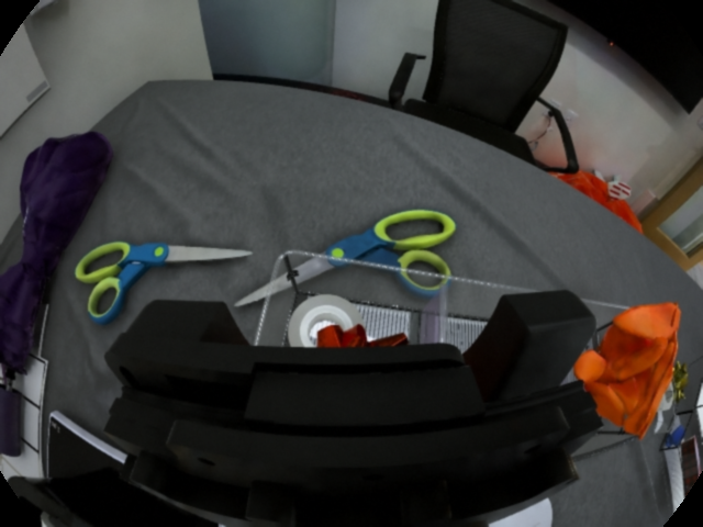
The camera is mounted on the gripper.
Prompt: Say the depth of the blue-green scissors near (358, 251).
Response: 231 mm

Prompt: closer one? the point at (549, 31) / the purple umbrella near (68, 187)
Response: the purple umbrella near (68, 187)

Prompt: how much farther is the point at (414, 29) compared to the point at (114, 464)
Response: 928 mm

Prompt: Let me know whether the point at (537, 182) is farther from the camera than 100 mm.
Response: yes

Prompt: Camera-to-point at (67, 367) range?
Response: 158 mm

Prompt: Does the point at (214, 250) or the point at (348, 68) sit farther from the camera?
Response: the point at (348, 68)

